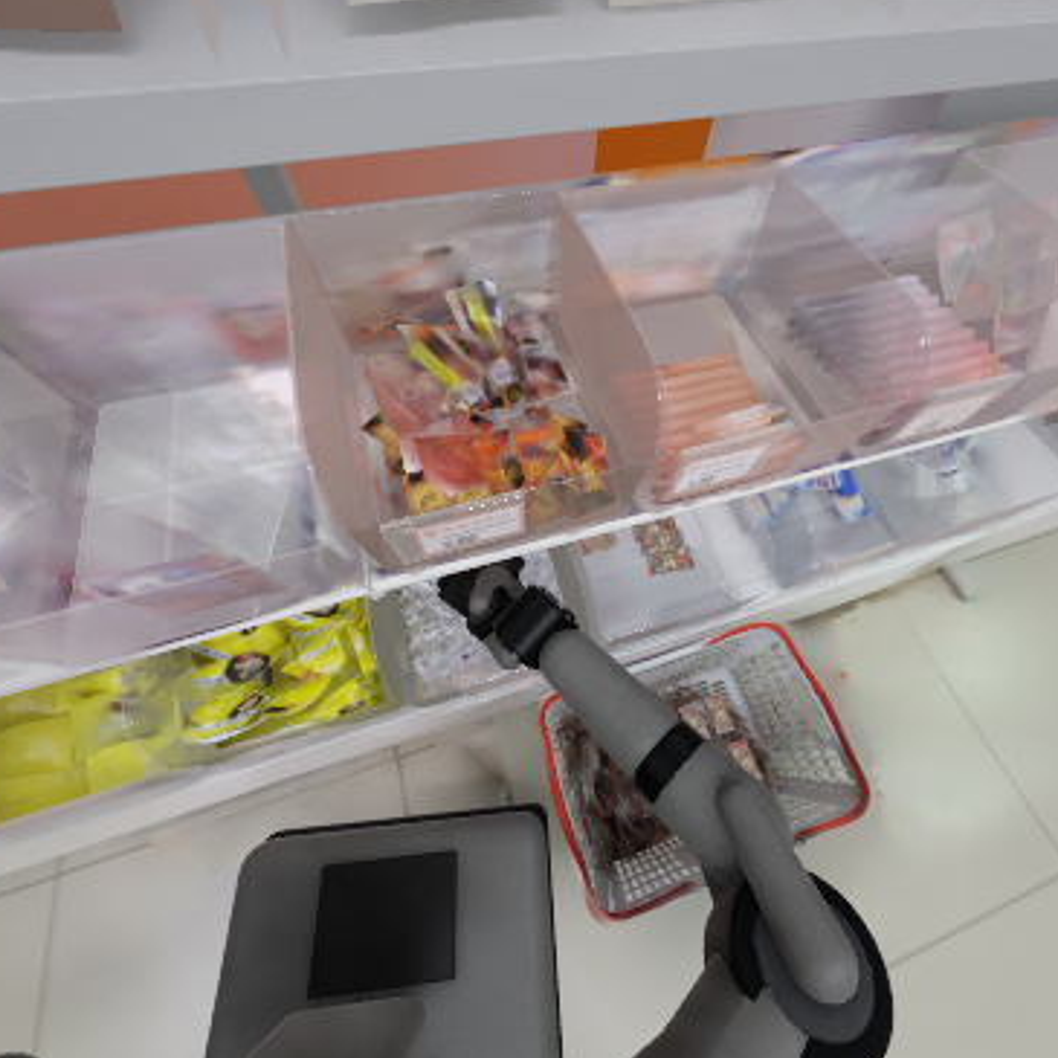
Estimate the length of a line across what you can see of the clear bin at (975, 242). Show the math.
Real size ≈ 31.9 cm
Opposite edges: (935, 151), (1002, 416)
Apparent size = √((1002 − 935)² + (416 − 151)²) = 273 px
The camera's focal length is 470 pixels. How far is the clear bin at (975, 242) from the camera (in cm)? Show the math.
Distance = focal length × real size ÷ apparent size = 470 × 31.9 ÷ 273 = 54.9 cm
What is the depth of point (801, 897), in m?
0.264
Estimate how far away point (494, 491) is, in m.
0.419
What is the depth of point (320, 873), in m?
0.711
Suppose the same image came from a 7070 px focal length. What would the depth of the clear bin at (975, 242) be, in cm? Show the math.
Distance = focal length × real size ÷ apparent size = 7070 × 31.9 ÷ 273 = 826.1 cm
